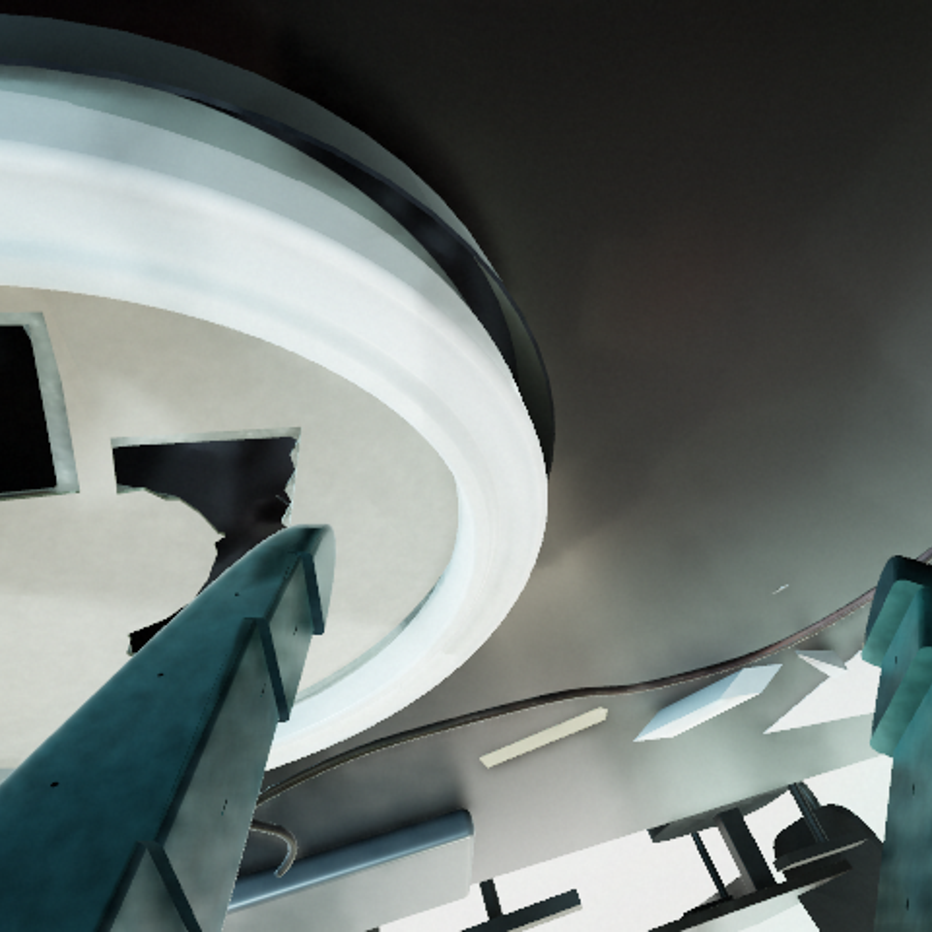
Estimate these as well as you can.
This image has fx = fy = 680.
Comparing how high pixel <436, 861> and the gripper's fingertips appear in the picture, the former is lower.
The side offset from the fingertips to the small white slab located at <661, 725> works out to 10.4 centimetres right.
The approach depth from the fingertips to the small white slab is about 15.1 centimetres.
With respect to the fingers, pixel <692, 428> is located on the right.
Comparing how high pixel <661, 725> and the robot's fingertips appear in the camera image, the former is lower.
